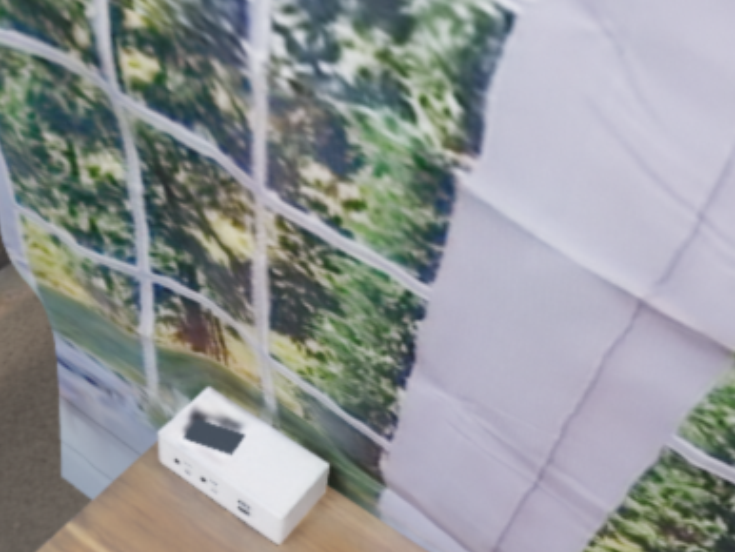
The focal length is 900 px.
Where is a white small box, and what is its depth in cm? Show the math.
Position in the image: (258, 457)
Opposite edges: (175, 415), (309, 509)
Size in pixels = sqrt((309 - 175)^2 + (509 - 415)^2) = 164 px
Real size: about 14.5 cm
Distance = focal length * real size / size in pixels = 900 * 14.5 / 164 = 79.6 cm
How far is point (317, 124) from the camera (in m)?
0.498
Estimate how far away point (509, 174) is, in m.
0.429
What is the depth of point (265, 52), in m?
0.485
